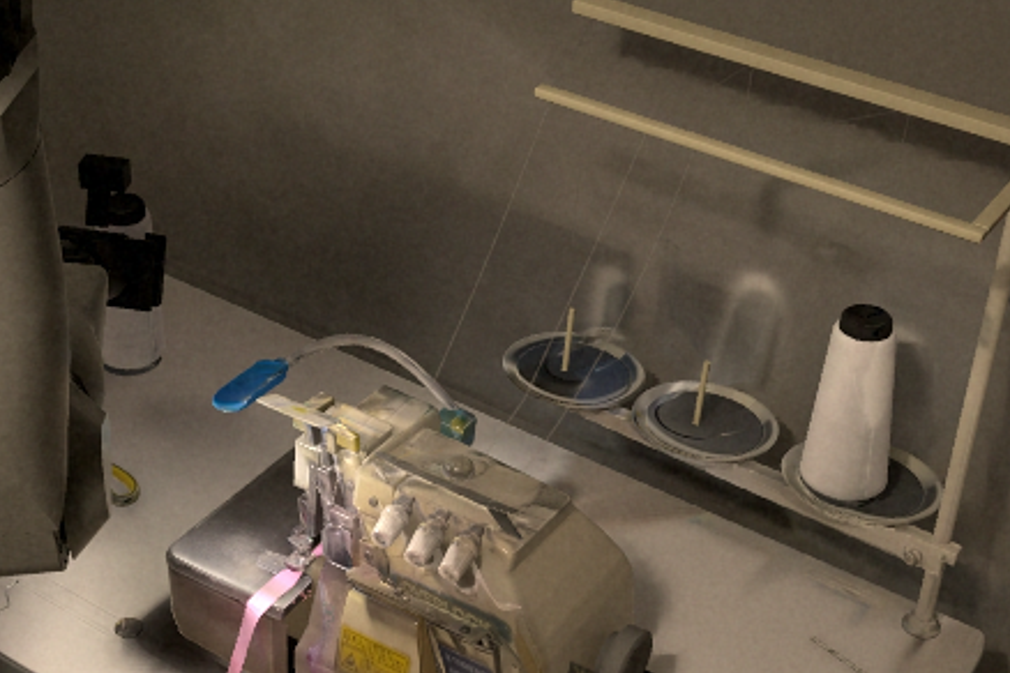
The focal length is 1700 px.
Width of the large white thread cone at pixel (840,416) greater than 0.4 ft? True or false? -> false
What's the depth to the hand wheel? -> 4.4 ft
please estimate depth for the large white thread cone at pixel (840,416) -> 4.7 ft
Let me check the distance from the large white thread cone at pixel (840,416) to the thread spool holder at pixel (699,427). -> 0.6 ft
